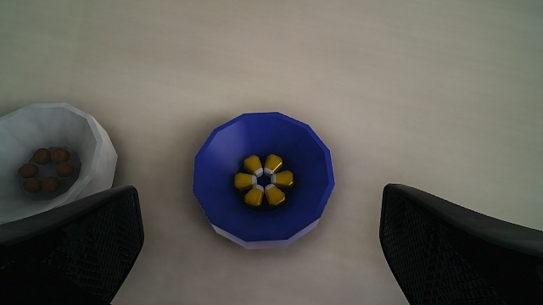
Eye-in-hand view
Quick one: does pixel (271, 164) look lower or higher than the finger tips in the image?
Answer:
higher
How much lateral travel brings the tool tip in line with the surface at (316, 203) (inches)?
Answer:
0.8 inches right
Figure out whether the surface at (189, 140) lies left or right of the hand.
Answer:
left
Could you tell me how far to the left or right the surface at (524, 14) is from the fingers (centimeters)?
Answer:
16.5 centimeters right
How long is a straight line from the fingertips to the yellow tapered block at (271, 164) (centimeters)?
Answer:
4.0 centimeters
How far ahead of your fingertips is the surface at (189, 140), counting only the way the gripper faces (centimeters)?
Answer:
6.0 centimeters
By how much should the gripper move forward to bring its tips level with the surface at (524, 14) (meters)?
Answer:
0.124 meters
